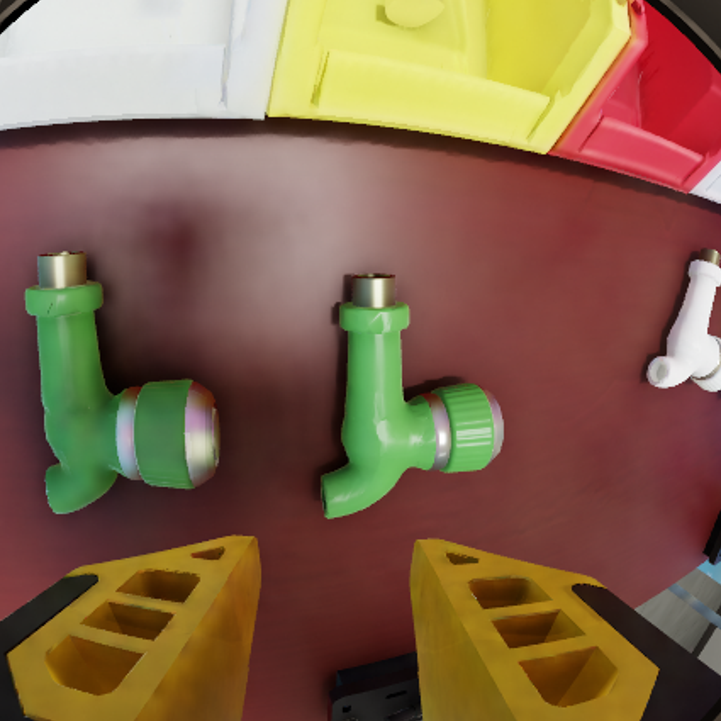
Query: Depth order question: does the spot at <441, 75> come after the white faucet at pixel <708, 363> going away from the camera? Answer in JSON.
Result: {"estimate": false}
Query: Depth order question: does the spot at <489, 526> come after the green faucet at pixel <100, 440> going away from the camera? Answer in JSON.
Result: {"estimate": true}
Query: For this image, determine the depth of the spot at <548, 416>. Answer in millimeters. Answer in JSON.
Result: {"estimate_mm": 262}
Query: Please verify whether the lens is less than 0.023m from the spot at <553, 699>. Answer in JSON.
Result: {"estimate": false}
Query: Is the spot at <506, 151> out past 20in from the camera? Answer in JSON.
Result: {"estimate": false}
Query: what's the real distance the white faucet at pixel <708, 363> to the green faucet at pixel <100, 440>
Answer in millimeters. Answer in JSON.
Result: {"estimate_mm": 358}
